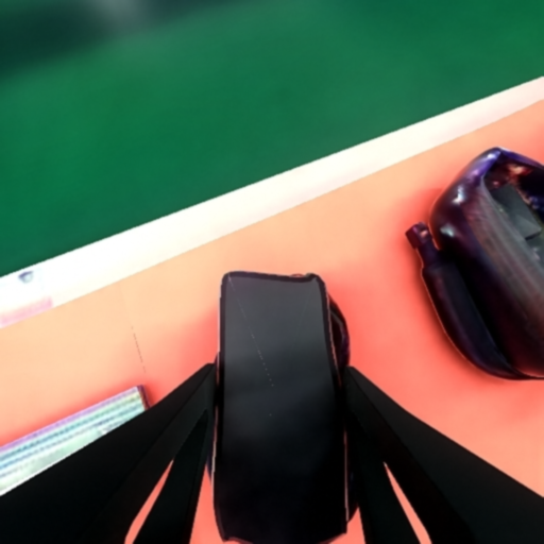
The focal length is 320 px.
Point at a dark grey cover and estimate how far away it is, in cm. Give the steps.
Position in the image: (293, 423)
Endpoints: (215, 407), (342, 407)
Size in pixels = 342 - 215 = 127 px
Real size ≈ 4.1 cm
Distance from the camera = focal length · real size / size in pixels = 320 · 4.1 / 127 = 10.3 cm
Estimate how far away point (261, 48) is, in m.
0.238
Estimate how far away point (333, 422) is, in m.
0.101
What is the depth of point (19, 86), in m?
0.239
